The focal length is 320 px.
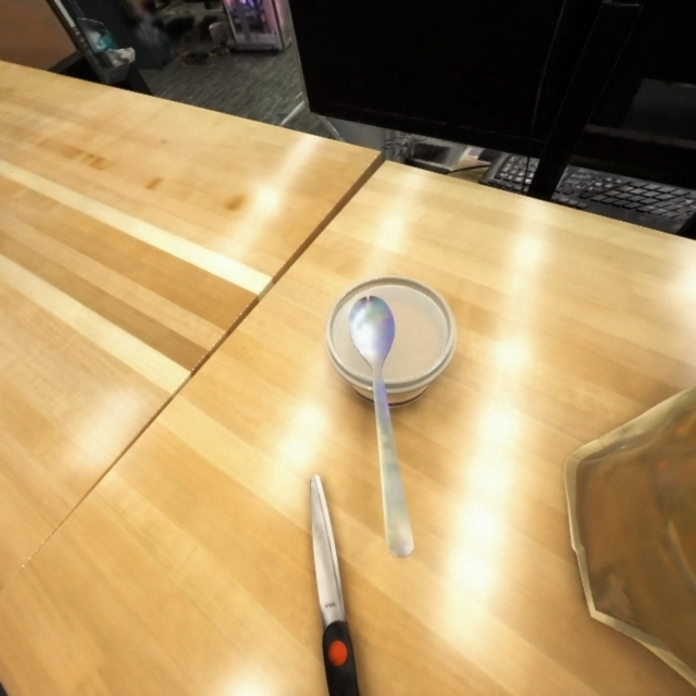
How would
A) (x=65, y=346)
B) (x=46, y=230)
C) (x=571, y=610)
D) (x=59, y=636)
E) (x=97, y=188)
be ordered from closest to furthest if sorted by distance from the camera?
(x=571, y=610) → (x=59, y=636) → (x=65, y=346) → (x=46, y=230) → (x=97, y=188)

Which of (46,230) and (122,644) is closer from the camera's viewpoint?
(122,644)

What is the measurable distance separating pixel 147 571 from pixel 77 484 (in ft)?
0.342

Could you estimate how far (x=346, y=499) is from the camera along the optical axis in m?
0.238

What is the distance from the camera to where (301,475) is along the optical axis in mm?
250

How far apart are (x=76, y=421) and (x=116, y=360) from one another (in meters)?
0.065

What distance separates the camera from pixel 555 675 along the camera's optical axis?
0.182 meters

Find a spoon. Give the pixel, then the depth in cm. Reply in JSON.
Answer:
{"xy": [373, 348], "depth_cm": 21.8}

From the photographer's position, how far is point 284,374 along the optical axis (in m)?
0.294

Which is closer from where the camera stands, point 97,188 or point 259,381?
point 259,381

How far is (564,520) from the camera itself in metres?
0.216

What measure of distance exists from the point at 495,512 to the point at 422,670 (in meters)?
0.101

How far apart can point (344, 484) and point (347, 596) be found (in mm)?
68

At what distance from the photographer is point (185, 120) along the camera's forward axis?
551 mm

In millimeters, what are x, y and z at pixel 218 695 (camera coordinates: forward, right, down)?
(194, -78, 209)

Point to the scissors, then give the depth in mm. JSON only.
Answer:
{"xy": [333, 628], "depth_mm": 191}

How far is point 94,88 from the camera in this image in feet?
2.148

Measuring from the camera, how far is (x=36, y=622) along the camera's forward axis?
0.223m

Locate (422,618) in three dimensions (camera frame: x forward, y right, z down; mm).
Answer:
(200, 46, 168)
